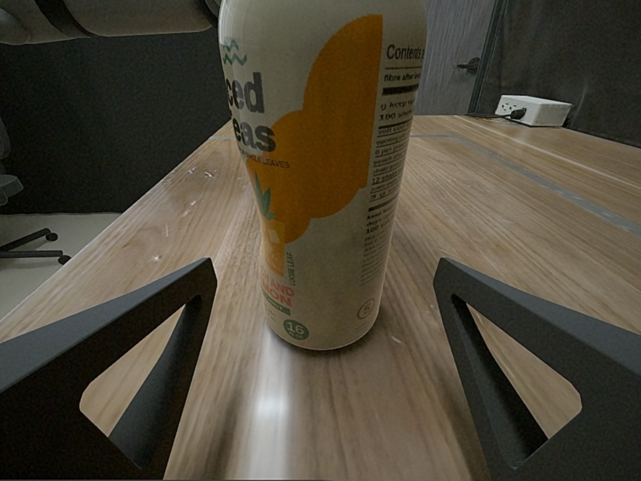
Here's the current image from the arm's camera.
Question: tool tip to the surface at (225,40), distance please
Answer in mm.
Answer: My estimate: 81 mm.

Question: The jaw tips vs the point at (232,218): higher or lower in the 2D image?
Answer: The jaw tips are lower in the 2D image.

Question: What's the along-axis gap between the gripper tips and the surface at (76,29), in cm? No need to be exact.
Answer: The surface at (76,29): 25 cm.

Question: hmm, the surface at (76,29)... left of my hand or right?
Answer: Confirmed: left.

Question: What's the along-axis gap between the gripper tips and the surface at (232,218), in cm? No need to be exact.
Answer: Roughly 14 cm.

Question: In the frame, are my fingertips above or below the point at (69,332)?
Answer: The fingertips appear above the point at (69,332) in the frame.

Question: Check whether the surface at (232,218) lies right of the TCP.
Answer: No

